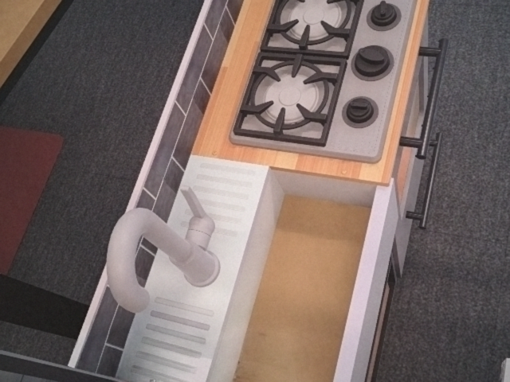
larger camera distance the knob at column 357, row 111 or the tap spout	the knob
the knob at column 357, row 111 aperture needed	1.4 inches
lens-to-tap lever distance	28.3 inches
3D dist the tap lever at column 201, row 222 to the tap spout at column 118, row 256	7.5 inches
